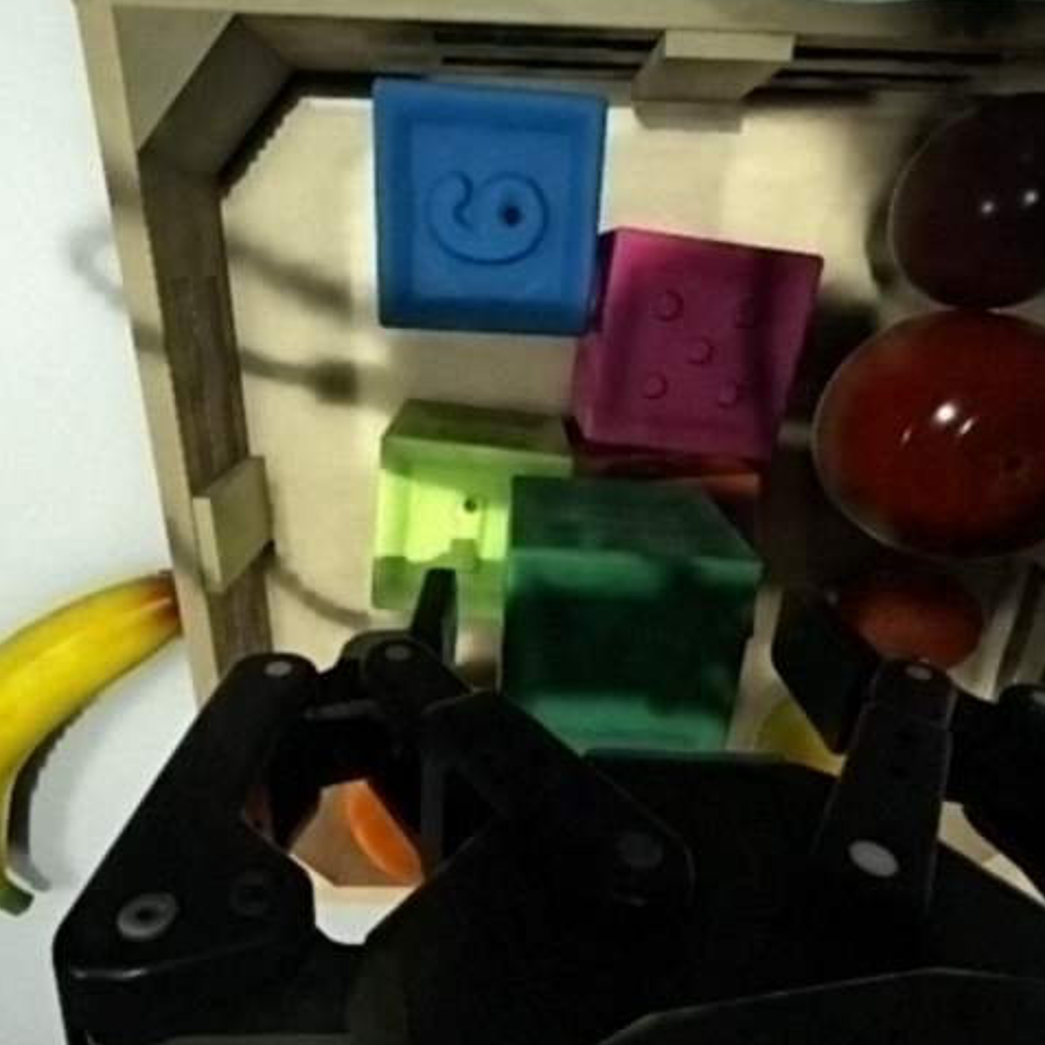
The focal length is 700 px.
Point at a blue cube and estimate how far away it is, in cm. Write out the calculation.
Pixel: (443, 187)
Endpoints: (374, 202), (600, 215)
Size in the image = sqrt((600 - 374)^2 + (215 - 202)^2) = 226 px
True size ≈ 5.4 cm
Distance from the camera = focal length * true size / size in the image = 700 * 5.4 / 226 = 16.7 cm
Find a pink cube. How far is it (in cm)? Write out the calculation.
Pixel: (726, 364)
Endpoints: (678, 450), (709, 238)
Size in the image = sqrt((709 - 678)^2 + (450 - 238)^2) = 214 px
True size ≈ 5.4 cm
Distance from the camera = focal length * true size / size in the image = 700 * 5.4 / 214 = 17.7 cm
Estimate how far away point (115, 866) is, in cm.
7.3
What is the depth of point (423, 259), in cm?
17.5
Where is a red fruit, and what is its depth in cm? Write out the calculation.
Pixel: (929, 388)
Endpoints: (965, 309), (965, 560)
Size in the image = 560 - 309 = 251 px
True size ≈ 7.0 cm
Distance from the camera = focal length * true size / size in the image = 700 * 7.0 / 251 = 19.5 cm
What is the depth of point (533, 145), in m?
0.166
